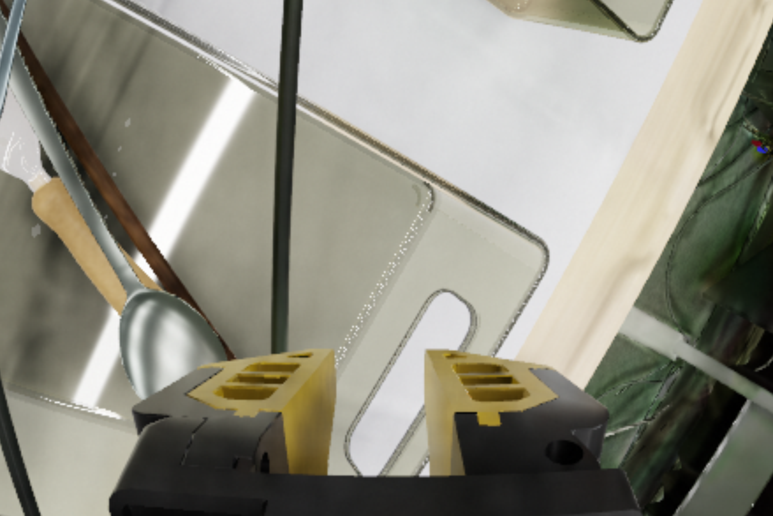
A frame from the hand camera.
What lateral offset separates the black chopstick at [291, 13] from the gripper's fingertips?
Probably 2 cm to the left.
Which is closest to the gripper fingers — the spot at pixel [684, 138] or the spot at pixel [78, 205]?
The spot at pixel [78, 205] — that one's closer.
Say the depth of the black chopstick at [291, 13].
Approximately 15 cm.
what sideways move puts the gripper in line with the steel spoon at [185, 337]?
Just about 7 cm to the left.
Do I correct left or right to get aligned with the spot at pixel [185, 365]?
For the spot at pixel [185, 365], it's left.
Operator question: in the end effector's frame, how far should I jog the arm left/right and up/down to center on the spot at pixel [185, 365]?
It's 7 cm to the left and 4 cm down in the gripper's frame.
